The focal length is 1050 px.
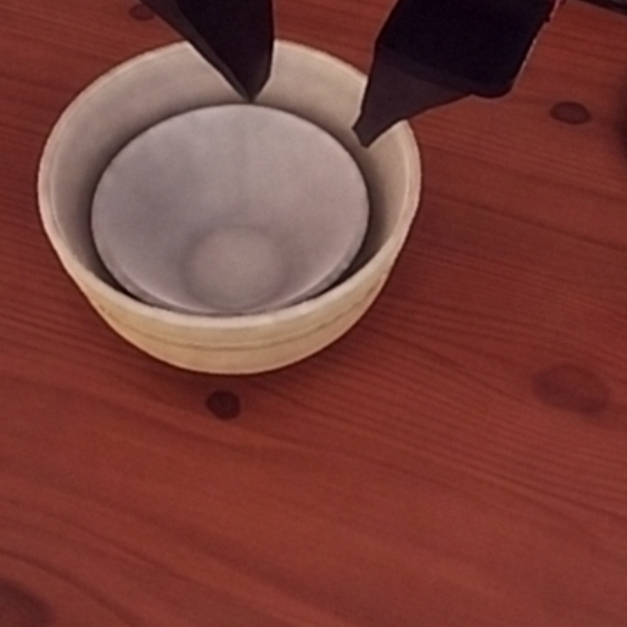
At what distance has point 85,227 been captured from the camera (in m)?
0.346

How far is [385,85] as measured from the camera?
21.8 cm

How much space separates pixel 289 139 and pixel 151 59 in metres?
0.054

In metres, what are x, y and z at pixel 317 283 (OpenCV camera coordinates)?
(0.001, -0.010, 0.322)

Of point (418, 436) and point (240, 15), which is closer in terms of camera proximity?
point (240, 15)

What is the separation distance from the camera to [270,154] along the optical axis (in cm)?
36.7

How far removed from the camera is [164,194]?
0.363 metres

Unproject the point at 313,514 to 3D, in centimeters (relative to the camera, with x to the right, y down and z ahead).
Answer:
(0.0, 6.0, 32.9)

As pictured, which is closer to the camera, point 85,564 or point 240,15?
point 240,15

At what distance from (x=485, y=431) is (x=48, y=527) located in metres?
0.138

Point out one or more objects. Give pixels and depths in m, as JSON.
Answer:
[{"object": "white bowl", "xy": [299, 200], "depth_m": 0.367}]

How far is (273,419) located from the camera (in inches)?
13.61

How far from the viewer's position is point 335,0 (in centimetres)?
45.4

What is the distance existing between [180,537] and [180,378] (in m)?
0.053

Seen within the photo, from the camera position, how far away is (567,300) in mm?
371

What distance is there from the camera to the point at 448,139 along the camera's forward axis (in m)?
0.411

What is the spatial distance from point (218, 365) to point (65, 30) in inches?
7.84
